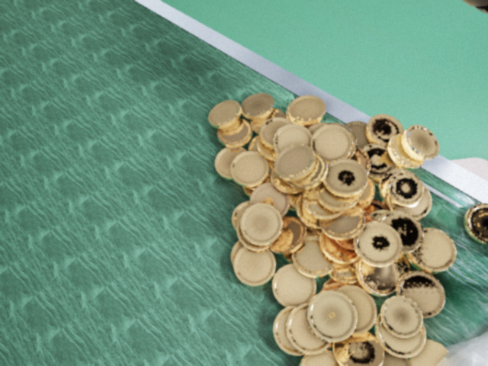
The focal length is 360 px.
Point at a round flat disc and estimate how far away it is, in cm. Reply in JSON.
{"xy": [404, 318], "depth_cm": 54.9}
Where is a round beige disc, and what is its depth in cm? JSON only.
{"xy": [313, 268], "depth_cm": 59.6}
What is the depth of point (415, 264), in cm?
59.8
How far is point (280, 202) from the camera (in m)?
0.653
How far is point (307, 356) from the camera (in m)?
0.552
